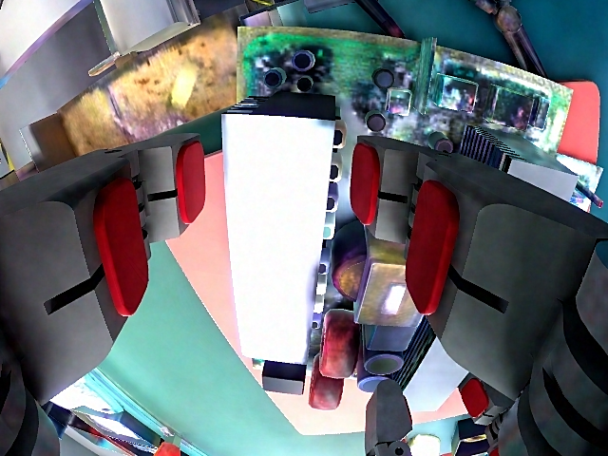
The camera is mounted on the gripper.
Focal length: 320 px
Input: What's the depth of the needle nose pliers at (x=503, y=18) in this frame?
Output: Close to 5.5 inches.
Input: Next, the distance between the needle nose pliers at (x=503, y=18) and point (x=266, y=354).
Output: They're about 11.0 inches apart.
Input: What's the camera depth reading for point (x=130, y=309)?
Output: It's about 2.5 inches away.
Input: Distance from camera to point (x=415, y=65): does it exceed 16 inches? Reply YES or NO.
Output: NO
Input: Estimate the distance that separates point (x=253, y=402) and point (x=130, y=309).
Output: Roughly 17.6 inches.
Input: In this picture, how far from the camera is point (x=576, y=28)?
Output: Looks like 5.4 inches.
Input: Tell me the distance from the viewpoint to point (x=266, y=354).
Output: The camera is 8.3 inches from point (x=266, y=354).
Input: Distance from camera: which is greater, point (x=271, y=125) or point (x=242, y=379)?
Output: Point (x=242, y=379) lies farther out.
